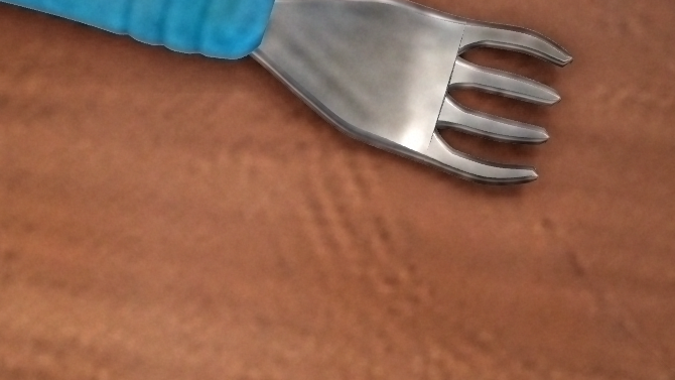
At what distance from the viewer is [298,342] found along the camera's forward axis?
0.184 m

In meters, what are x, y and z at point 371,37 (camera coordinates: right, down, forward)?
(0.006, -0.025, 0.184)

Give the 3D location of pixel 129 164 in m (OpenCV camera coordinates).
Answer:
(-0.034, -0.004, 0.186)

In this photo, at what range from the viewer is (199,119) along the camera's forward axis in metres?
0.187

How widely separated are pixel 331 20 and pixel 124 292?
2.20 inches

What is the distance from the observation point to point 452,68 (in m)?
0.186

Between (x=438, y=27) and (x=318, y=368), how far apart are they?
0.060 m

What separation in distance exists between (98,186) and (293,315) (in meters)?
0.039

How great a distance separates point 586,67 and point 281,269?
0.062 meters

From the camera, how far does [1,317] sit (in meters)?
0.184

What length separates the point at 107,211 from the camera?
18.5 cm

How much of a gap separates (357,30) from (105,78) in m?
0.043

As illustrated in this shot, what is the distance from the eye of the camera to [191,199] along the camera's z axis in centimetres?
18.6

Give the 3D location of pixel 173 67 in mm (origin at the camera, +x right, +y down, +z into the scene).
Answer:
(-27, -21, 188)

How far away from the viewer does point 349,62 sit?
0.600 feet

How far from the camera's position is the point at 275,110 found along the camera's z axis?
7.37 inches

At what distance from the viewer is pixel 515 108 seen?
0.188 metres
